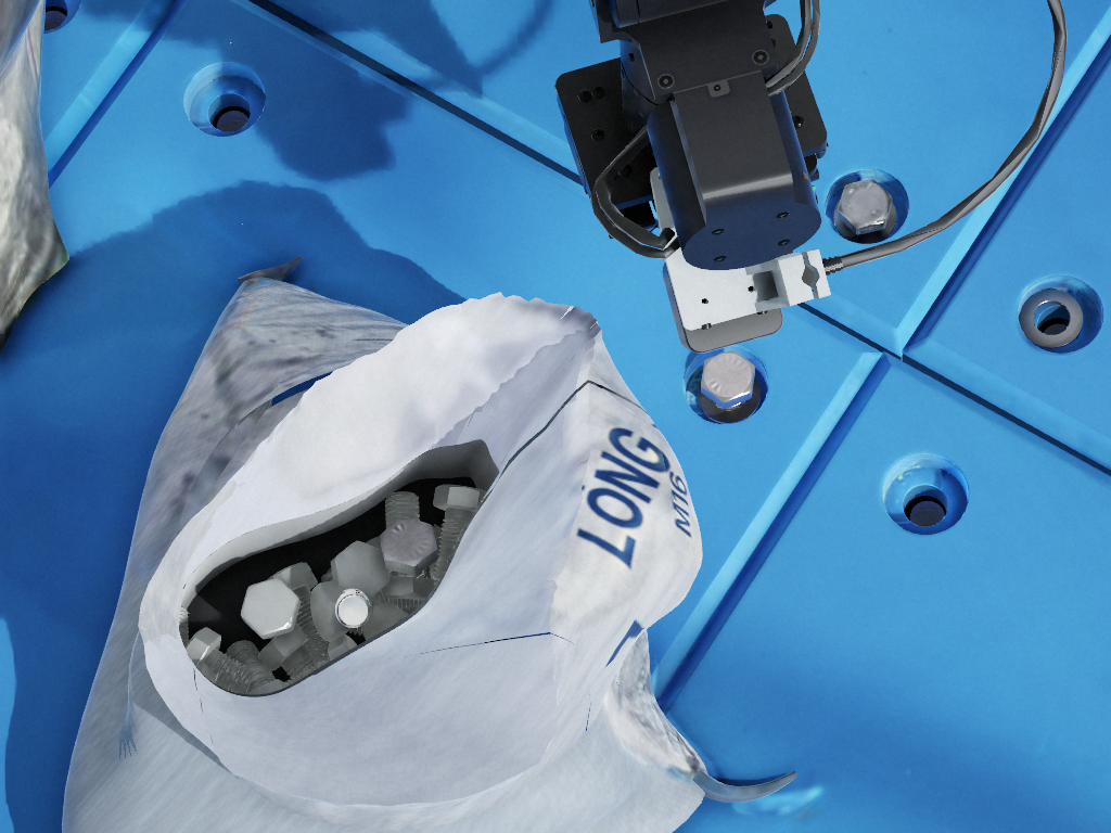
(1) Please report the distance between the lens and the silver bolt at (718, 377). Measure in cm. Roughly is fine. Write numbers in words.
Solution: Two hundred six centimetres
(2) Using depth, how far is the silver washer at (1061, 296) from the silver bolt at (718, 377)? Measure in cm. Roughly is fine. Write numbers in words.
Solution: Seventeen centimetres
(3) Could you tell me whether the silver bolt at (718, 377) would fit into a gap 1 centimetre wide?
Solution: Nope
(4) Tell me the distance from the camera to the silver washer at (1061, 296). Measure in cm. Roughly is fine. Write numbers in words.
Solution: Two hundred nine centimetres
